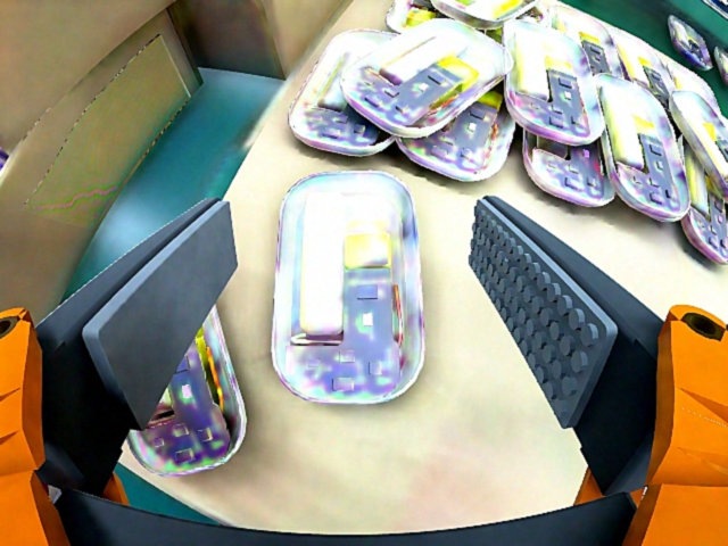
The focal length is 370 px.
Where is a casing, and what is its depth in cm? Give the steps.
Location: (328, 348)
Edge pixels: (274, 287), (422, 287)
Apparent size = 422 - 274 = 148 px
Actual size ~ 5.2 cm
Distance = focal length * actual size / apparent size = 370 * 5.2 / 148 = 13.0 cm
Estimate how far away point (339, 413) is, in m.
0.13
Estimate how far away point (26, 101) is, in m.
0.09
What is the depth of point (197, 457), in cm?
10.8
